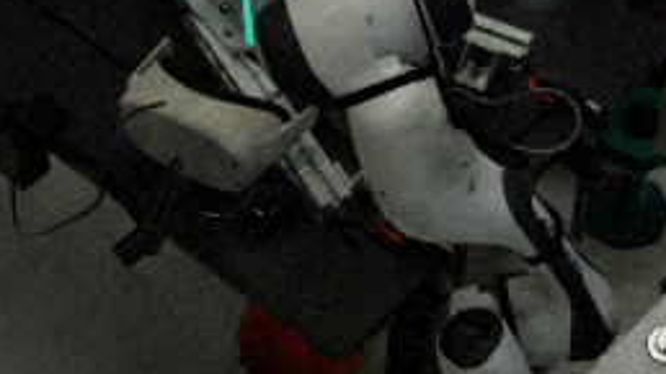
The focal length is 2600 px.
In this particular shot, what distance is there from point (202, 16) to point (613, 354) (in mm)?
602

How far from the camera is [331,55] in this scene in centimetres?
246.3

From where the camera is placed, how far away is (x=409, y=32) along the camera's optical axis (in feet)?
8.08

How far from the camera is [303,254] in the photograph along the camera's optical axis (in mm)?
2837

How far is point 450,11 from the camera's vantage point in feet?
8.07

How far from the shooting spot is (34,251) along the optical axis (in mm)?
3695

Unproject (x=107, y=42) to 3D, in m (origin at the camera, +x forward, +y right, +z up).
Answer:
(2.994, -0.261, 0.167)

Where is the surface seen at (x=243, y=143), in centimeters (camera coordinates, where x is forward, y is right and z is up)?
(273.8, -9.4, 4.6)

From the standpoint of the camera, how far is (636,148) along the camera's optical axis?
3563 mm

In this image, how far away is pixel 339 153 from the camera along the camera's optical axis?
2.90 m

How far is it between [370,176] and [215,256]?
1.248 ft

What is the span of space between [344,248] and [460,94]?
0.25m

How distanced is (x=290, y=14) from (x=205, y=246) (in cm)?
44.4

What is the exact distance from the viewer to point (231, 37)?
9.656 ft

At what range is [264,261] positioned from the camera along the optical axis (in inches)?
111.39

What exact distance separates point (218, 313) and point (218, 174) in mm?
890

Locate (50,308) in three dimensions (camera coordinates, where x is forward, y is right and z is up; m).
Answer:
(3.637, -0.397, -0.170)

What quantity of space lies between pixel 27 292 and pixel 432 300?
96.1 centimetres
